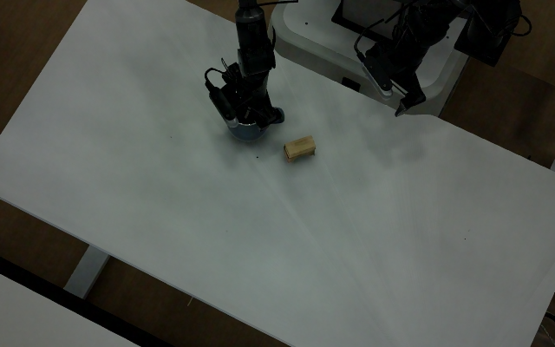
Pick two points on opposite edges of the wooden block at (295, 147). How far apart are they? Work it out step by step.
Real size ≈ 6.2 cm
Edges: (286, 151), (313, 142)
Size in pixels = √((313 − 286)² + (151 − 142)²) = 28 px
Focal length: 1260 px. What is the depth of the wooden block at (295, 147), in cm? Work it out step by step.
Distance = focal length × real size / size in pixels = 1260 × 6.2 / 28 = 279.0 cm
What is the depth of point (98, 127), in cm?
271.8
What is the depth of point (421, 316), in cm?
257.2
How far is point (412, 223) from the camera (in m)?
2.644
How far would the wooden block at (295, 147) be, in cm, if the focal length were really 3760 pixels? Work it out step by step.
Distance = focal length × real size / size in pixels = 3760 × 6.2 / 28 = 832.6 cm
